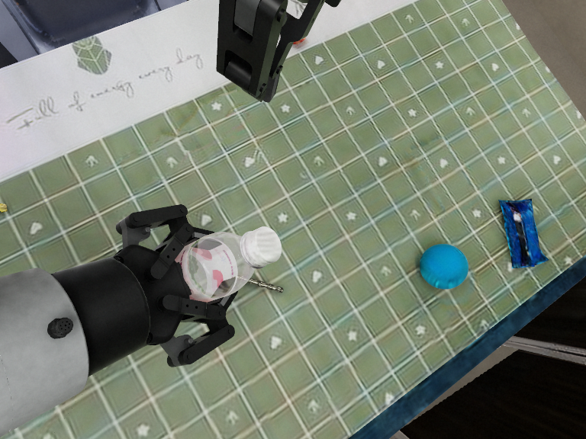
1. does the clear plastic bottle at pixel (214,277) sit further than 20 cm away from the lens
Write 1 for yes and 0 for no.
1
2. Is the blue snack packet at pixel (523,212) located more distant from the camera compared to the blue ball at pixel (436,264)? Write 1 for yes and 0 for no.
1
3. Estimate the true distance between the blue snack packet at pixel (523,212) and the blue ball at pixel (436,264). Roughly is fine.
20 cm
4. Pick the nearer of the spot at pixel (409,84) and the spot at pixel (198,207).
the spot at pixel (198,207)
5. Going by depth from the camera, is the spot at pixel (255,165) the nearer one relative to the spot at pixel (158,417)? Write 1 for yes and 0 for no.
0
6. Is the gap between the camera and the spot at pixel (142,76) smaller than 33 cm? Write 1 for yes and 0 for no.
0
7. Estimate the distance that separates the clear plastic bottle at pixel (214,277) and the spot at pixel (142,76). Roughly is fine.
38 cm
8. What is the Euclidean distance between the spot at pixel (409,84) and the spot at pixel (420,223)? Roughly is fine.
24 cm
